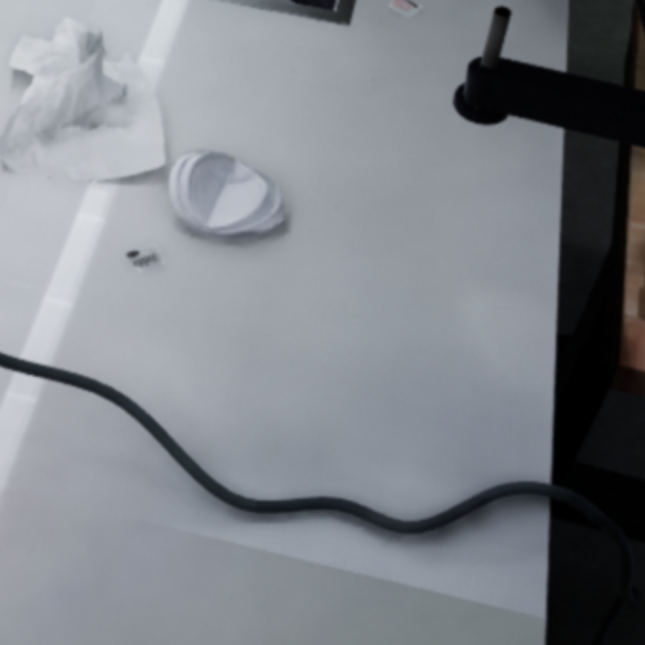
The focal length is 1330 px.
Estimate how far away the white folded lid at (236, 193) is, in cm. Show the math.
Actual span ≈ 9.1 cm
Edge pixels: (169, 193), (281, 193)
Span in the image = 281 − 169 = 112 px
Distance = focal length × actual span / span in the image = 1330 × 9.1 / 112 = 108.1 cm
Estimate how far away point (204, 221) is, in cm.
105.3
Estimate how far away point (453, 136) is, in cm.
115.6
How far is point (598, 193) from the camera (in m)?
2.357
